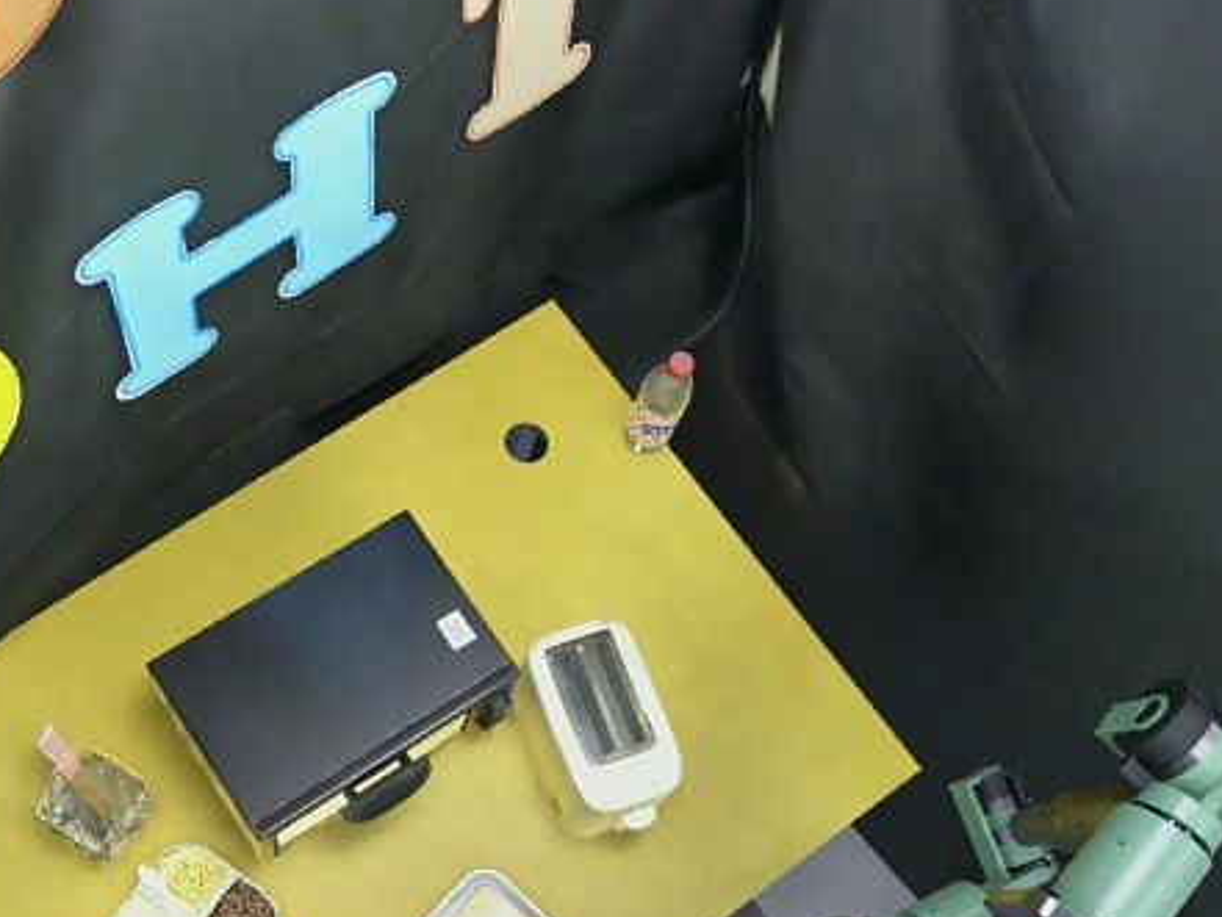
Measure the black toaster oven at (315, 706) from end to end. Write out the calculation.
True size ≈ 35.6 cm
Edges: (207, 772), (478, 610)
Apparent size = √((478 - 207)² + (772 - 610)²) = 316 px
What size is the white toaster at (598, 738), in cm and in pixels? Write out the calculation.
True size ≈ 24.3 cm
Edges: (556, 632), (634, 827)
Apparent size = √((634 - 556)² + (827 - 632)²) = 210 px
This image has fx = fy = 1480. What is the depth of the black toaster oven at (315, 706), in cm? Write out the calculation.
Depth = focal length × true size / apparent size = 1480 × 35.6 / 316 = 166.7 cm
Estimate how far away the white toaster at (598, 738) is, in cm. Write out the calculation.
Depth = focal length × true size / apparent size = 1480 × 24.3 / 210 = 171.3 cm
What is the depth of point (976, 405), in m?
1.686
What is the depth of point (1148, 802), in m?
1.331
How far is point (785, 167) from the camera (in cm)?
184.2
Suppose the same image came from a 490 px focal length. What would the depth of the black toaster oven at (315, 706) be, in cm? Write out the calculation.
Depth = focal length × true size / apparent size = 490 × 35.6 / 316 = 55.2 cm
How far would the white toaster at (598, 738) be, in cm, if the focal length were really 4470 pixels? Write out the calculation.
Depth = focal length × true size / apparent size = 4470 × 24.3 / 210 = 517.2 cm
